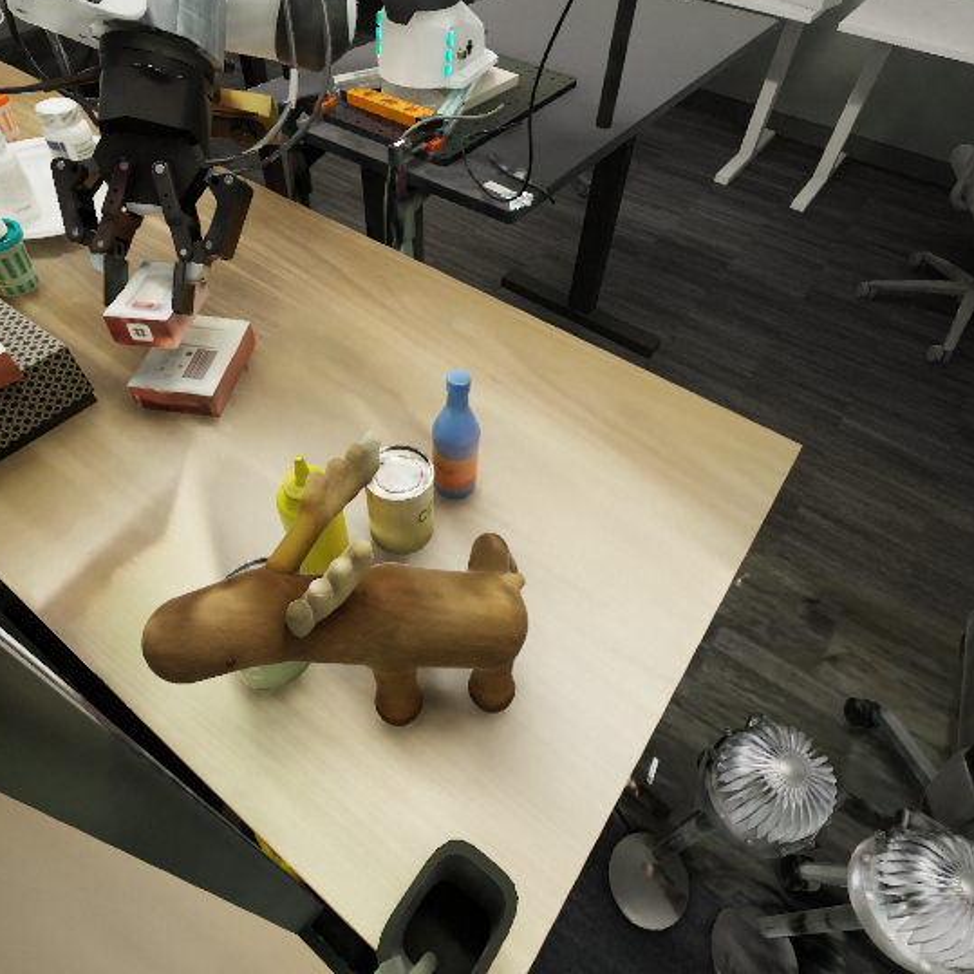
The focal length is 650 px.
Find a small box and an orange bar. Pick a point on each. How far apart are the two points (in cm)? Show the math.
Small box: pixel (156, 318), depth ≈ 46.7 cm
Orange bar: pixel (412, 118), depth ≈ 101.3 cm
Difference in the image plane ≈ 44.6 cm
Depth difference = 101.3 - 46.7 = 54.6 cm
Total distance = √(difference in the image plane² + depth difference²) = √(44.6² + 54.6²) = 70.5 cm
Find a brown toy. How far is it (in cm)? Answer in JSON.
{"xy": [286, 618], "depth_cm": 27.3}
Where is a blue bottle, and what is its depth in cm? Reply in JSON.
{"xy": [454, 474], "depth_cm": 45.4}
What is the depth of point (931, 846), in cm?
77.1
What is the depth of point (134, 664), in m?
0.393
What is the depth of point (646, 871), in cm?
123.3
